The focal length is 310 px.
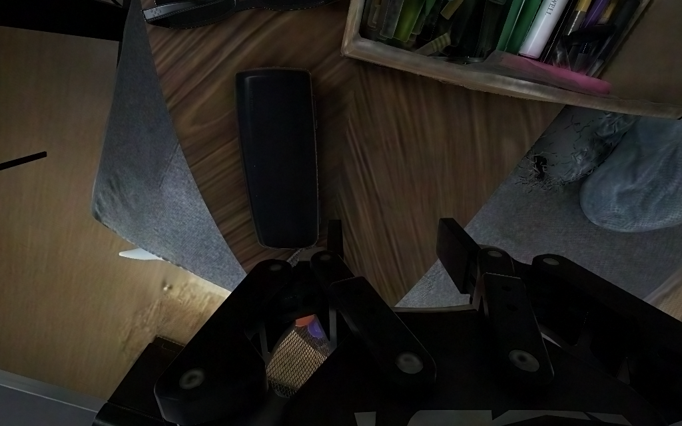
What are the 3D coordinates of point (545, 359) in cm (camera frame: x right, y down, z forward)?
(4.6, 3.3, 7.1)

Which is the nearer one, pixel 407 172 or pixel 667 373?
pixel 667 373

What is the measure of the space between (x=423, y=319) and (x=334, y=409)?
1.50 inches

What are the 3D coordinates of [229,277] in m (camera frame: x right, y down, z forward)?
(-0.327, 0.188, 0.921)

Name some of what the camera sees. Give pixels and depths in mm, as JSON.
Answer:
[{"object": "black case", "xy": [276, 152], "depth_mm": 251}, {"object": "white marker", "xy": [548, 16], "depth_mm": 206}, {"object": "pen", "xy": [631, 6], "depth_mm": 203}, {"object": "pencil", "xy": [577, 18], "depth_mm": 209}]

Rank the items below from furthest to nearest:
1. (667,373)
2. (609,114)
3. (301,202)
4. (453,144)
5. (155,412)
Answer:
(155,412) > (609,114) > (453,144) > (301,202) > (667,373)

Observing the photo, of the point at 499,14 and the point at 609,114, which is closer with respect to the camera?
the point at 499,14

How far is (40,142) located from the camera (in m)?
1.197

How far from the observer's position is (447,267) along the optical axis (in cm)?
15.4

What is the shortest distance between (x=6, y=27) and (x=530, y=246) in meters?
1.781

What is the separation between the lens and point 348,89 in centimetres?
26.6

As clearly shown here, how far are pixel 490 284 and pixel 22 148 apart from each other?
67.22 inches

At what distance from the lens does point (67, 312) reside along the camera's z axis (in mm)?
1531

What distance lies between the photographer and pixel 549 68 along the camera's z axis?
0.200 m

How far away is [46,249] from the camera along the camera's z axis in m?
1.389

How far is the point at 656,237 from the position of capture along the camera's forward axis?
84.6 centimetres

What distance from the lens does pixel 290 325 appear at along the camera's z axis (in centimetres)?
11.9
